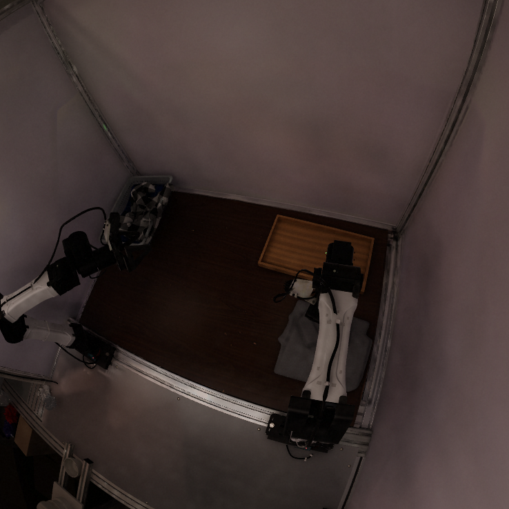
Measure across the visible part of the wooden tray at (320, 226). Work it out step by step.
Actual size ≈ 36.5 cm
Edge pixels: (277, 216), (373, 239)
Size in the image = √((373 − 277)² + (239 − 216)²) = 99 px
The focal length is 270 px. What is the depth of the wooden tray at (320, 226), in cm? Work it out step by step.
Distance = focal length × actual size / size in the image = 270 × 36.5 / 99 = 99.5 cm
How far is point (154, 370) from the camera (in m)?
0.799
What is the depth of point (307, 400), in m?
0.324
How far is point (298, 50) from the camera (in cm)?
51.2
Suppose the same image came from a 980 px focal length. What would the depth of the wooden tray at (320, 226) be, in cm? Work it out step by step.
Distance = focal length × actual size / size in the image = 980 × 36.5 / 99 = 361.3 cm
